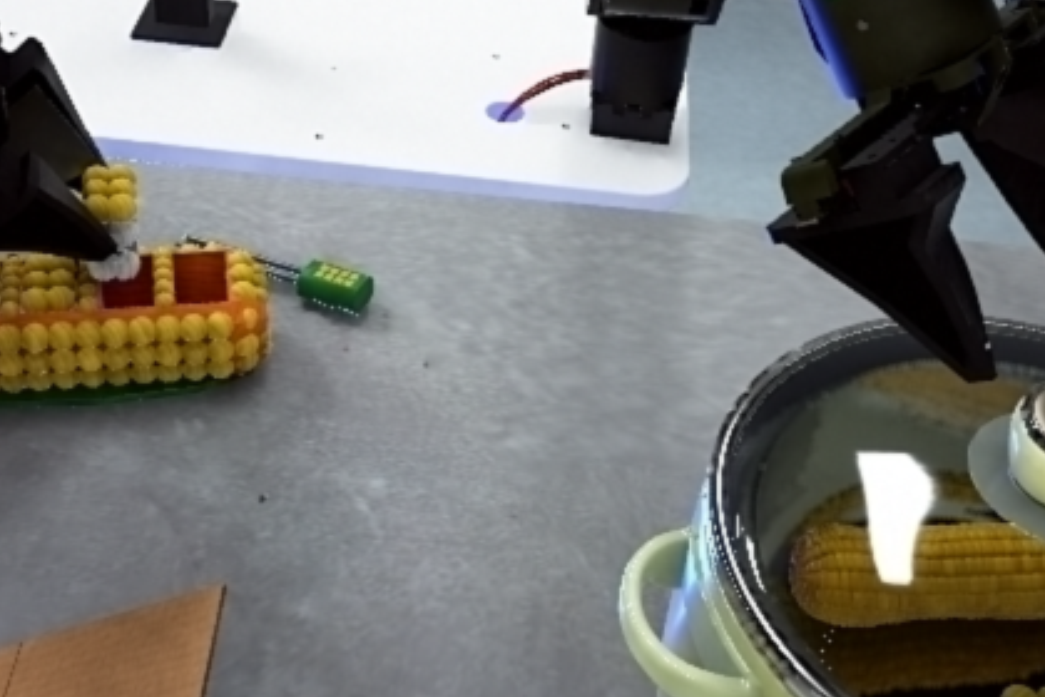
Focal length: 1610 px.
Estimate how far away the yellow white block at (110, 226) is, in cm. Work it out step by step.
Physical span ≈ 5.2 cm
Edges: (108, 169), (113, 278)
Span in the image = sqrt((113 - 108)^2 + (278 - 169)^2) = 109 px
Distance from the camera = focal length * physical span / span in the image = 1610 * 5.2 / 109 = 76.8 cm
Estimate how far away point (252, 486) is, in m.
0.760
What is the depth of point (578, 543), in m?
0.752
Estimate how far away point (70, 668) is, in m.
0.614
